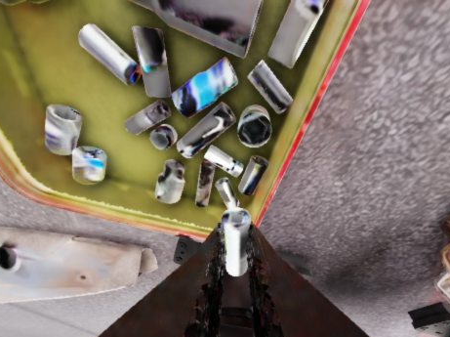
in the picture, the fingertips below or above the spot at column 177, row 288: Above
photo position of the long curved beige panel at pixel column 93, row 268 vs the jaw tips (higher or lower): Lower
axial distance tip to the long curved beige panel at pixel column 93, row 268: 4 in
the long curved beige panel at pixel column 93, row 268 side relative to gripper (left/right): Left
